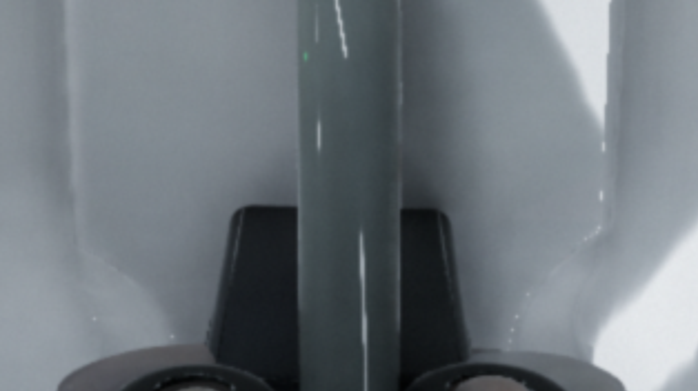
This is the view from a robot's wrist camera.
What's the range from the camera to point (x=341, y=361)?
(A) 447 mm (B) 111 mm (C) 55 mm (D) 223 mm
B
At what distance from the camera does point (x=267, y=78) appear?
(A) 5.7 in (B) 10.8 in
A
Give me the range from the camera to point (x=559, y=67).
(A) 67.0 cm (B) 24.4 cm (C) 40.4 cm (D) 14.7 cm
D
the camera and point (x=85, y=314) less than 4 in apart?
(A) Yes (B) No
B
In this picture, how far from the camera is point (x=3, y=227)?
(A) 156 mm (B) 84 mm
A
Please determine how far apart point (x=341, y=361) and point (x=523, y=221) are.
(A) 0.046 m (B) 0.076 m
A
